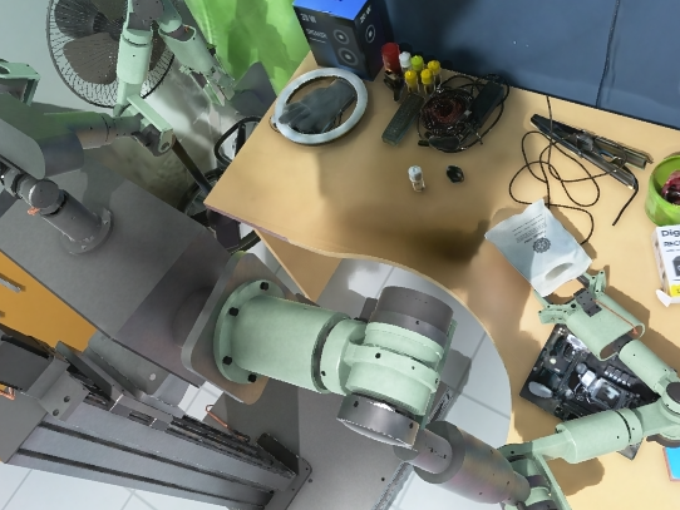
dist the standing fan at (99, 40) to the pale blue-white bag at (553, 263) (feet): 4
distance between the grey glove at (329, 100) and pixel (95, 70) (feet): 2
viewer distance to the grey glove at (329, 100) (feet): 5
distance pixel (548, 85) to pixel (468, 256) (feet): 2
